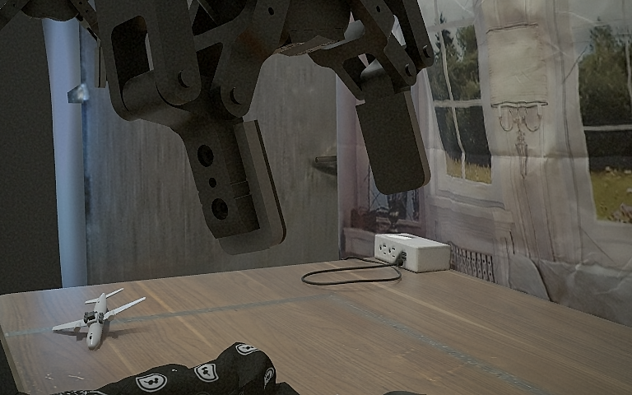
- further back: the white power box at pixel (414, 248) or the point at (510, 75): white power box at pixel (414, 248)
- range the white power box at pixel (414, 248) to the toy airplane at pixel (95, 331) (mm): 589
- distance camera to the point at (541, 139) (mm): 1080
